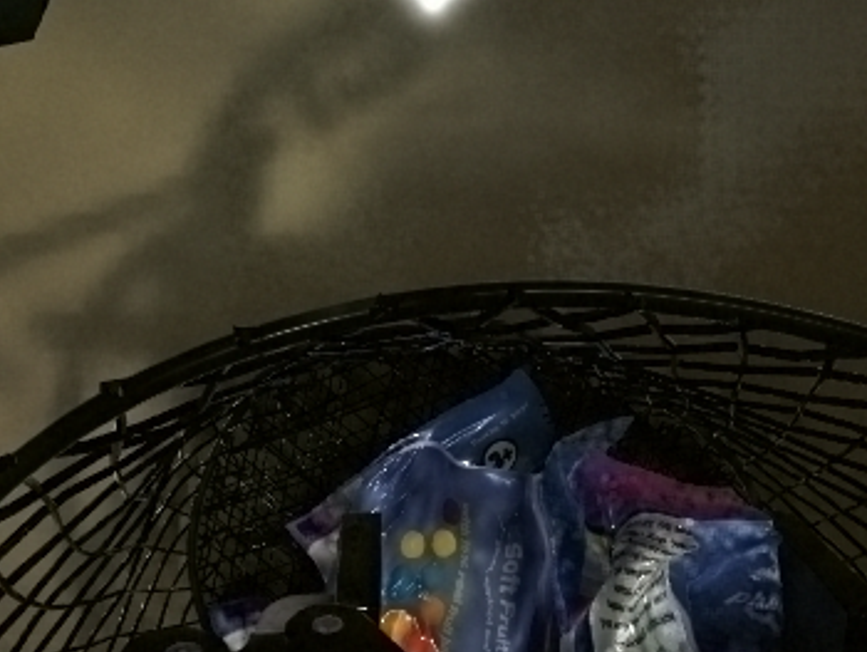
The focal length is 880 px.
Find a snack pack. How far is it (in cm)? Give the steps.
Location: (627, 551)
Endpoints: (560, 625), (779, 570)
Span in the image = √((779 − 560)² + (625 − 570)²) = 226 px
Actual span ≈ 3.9 cm
Depth = focal length × actual span ÷ span in the image = 880 × 3.9 ÷ 226 = 15.2 cm
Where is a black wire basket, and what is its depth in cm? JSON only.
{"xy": [323, 333], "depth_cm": 9.4}
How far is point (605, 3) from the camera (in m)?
0.184
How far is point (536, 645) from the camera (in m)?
0.190
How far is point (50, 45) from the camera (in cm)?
18.7
